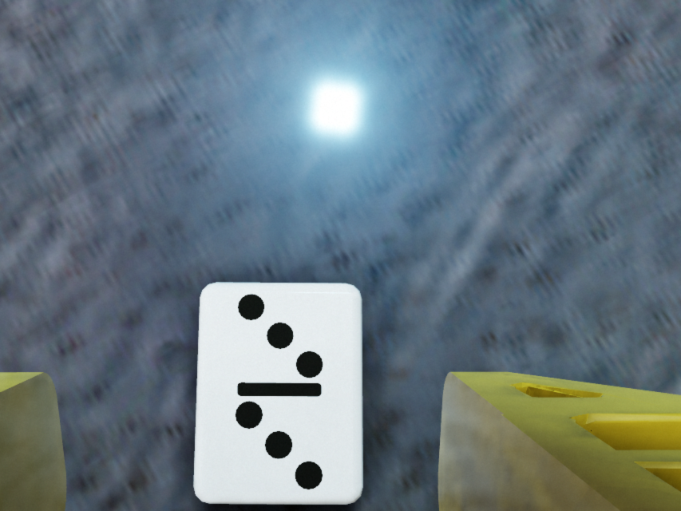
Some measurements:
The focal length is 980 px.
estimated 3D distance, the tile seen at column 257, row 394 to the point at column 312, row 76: 5.3cm
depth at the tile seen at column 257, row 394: 12.8cm
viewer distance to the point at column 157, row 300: 14.4cm
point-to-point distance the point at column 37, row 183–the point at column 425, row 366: 6.4cm
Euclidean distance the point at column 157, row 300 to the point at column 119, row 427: 1.9cm
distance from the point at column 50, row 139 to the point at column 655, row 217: 9.2cm
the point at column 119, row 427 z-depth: 13.9cm
